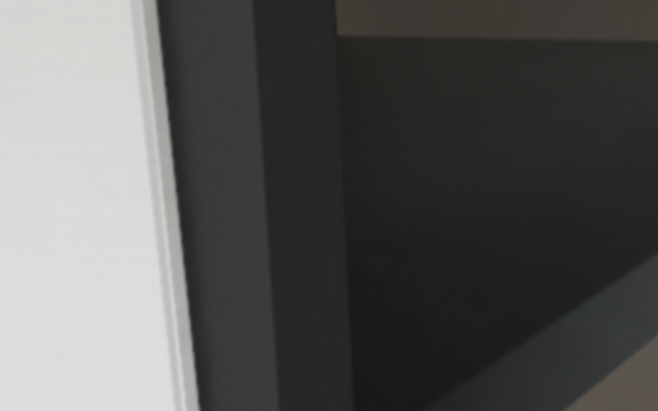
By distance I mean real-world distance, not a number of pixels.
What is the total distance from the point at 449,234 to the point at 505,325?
9.5 cm

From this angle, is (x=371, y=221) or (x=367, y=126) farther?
(x=367, y=126)

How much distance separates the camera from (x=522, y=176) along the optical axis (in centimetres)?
49.2

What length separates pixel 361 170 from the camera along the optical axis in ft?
1.71

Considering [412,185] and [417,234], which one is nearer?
[417,234]

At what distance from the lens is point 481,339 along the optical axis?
0.31 m

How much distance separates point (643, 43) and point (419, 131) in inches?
14.14

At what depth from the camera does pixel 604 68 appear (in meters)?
0.79

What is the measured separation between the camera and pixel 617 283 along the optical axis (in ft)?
1.16

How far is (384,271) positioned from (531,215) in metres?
0.08

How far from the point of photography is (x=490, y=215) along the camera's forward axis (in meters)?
0.43

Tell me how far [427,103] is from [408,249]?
29.8 centimetres

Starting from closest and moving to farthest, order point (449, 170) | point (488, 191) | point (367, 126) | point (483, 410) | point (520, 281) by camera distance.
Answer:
point (483, 410), point (520, 281), point (488, 191), point (449, 170), point (367, 126)

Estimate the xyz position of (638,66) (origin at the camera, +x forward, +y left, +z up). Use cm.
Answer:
(78.4, -19.7, 8.9)

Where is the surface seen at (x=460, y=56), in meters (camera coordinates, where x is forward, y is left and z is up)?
(0.884, -0.094, 0.106)

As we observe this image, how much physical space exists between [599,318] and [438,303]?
4.6 centimetres

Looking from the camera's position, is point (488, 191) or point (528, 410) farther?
point (488, 191)

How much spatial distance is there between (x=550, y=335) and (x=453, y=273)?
54 mm

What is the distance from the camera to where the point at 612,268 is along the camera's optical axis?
0.36 meters

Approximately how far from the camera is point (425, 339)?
315 mm

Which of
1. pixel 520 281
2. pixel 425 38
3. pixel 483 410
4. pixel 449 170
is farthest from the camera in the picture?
pixel 425 38

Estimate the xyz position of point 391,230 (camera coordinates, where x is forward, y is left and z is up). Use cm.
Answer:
(42.2, -2.1, -0.9)

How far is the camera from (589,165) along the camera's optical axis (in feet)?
1.66
